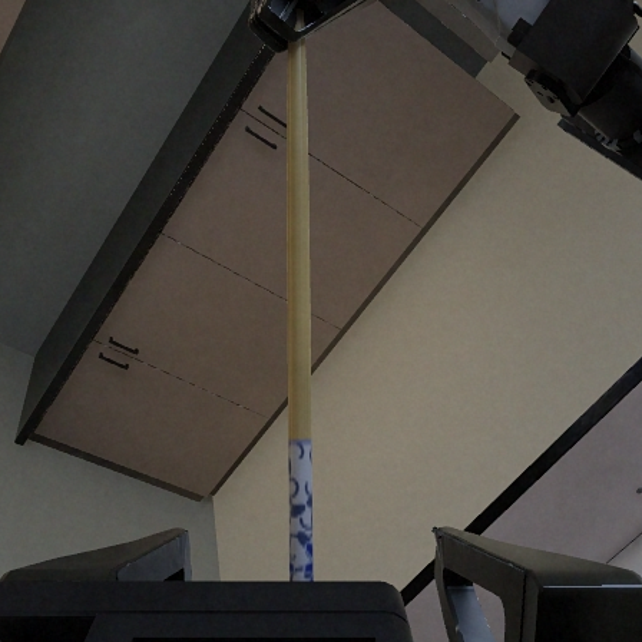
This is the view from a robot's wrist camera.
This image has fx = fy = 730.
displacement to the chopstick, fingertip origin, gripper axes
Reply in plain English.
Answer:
0.2 cm left, 1.2 cm up and 2.2 cm forward to reach the chopstick.
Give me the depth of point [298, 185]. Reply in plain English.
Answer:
About 22.5 cm from the camera.
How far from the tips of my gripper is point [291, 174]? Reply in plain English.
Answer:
Estimated at 11.2 cm.
